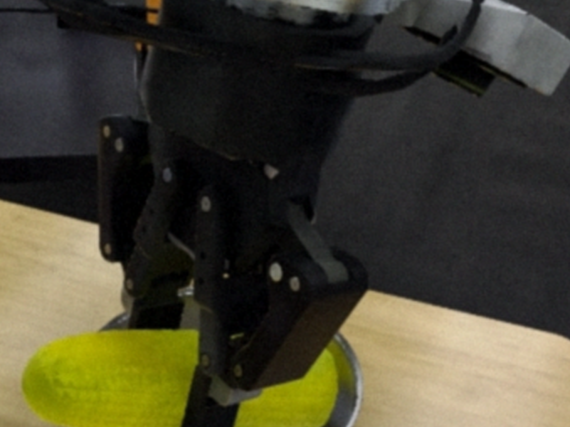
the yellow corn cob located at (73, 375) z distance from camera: 0.405m.
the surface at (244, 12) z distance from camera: 0.363m.
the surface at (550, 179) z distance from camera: 2.211m.
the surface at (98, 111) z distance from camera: 0.944m.
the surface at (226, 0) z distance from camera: 0.364m.
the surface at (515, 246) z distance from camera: 2.034m.
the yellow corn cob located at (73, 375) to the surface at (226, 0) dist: 0.143m.
